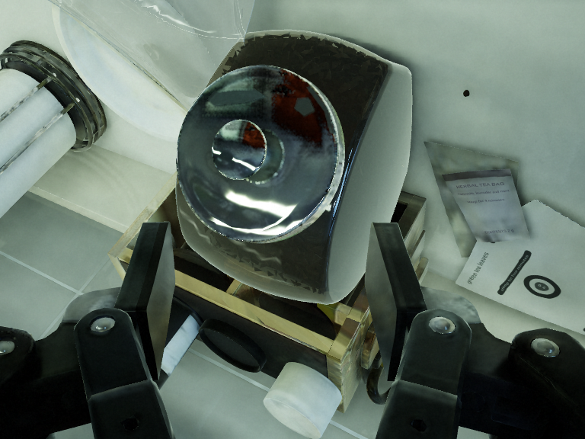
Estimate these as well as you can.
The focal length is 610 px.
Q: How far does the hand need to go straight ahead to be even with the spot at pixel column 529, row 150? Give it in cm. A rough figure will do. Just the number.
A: 32
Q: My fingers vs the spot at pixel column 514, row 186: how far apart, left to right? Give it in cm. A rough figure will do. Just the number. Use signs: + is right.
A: +22
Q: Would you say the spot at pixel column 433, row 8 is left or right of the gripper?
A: right
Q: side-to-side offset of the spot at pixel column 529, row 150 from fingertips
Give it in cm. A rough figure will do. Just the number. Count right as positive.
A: +22
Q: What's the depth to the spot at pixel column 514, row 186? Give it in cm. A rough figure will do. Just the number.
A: 53
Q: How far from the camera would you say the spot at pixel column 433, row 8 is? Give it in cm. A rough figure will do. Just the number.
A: 46
